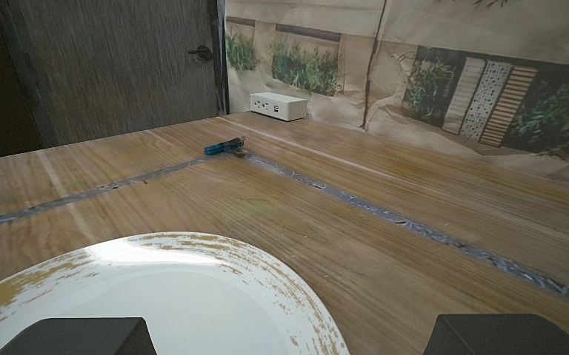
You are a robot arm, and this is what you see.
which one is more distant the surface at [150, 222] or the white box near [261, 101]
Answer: The white box near [261, 101].
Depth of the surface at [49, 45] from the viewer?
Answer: Roughly 133.2 centimetres.
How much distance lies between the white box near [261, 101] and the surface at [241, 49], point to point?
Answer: Roughly 18.6 centimetres.
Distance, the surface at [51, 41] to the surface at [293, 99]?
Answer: Roughly 142.2 centimetres.
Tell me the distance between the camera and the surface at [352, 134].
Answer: Roughly 58.3 centimetres.
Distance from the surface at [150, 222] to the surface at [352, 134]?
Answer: Roughly 43.5 centimetres.
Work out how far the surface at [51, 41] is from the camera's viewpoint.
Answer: Roughly 133.4 centimetres.
